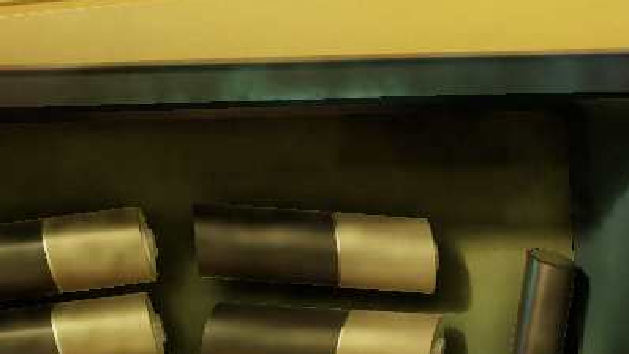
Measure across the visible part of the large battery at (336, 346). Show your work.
True size ≈ 4.9 cm
Endpoints: (202, 338), (443, 353)
Size in pixels = √((443 − 202)² + (353 − 338)²) = 241 px
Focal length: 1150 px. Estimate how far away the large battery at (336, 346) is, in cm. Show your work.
Distance from the camera = focal length × true size / size in pixels = 1150 × 4.9 / 241 = 23.4 cm
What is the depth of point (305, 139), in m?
0.244
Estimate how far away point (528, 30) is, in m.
0.246
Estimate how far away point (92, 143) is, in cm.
24.4
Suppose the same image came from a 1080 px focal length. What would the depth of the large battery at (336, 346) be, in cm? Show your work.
Distance from the camera = focal length × true size / size in pixels = 1080 × 4.9 / 241 = 22.0 cm
